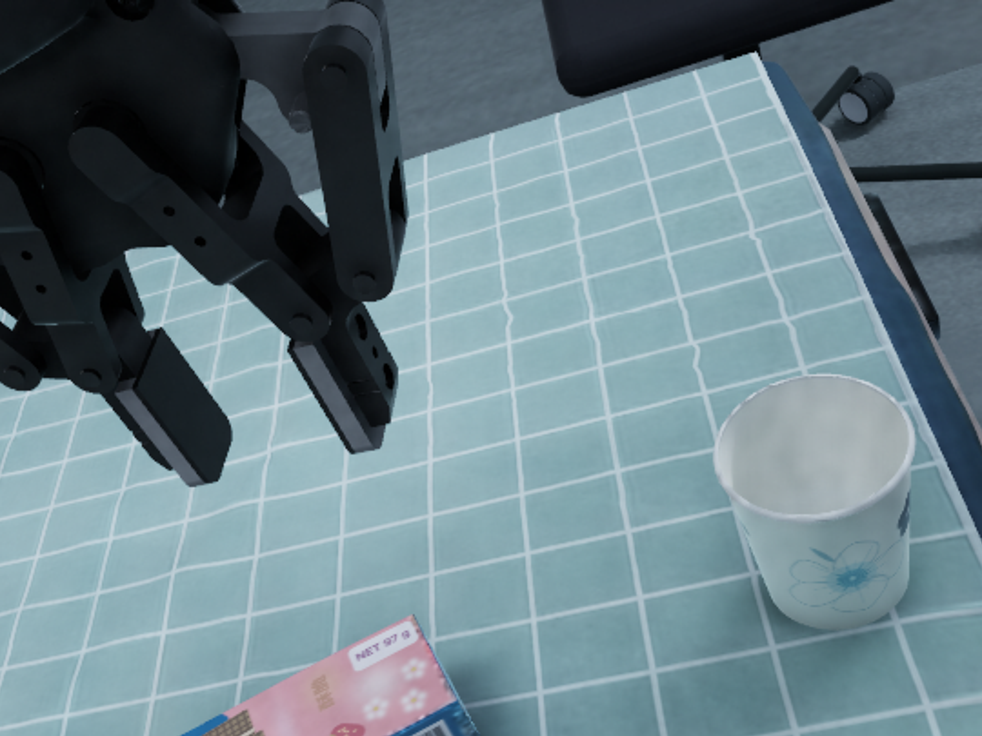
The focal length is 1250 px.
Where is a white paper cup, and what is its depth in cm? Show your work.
Pixel: (795, 509)
Opposite edges: (813, 374), (813, 626)
Span in the image = 626 - 374 = 252 px
Physical span: about 9.9 cm
Distance = focal length * physical span / span in the image = 1250 * 9.9 / 252 = 49.1 cm
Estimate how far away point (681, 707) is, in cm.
49.6
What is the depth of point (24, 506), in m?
0.754
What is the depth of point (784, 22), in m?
1.422
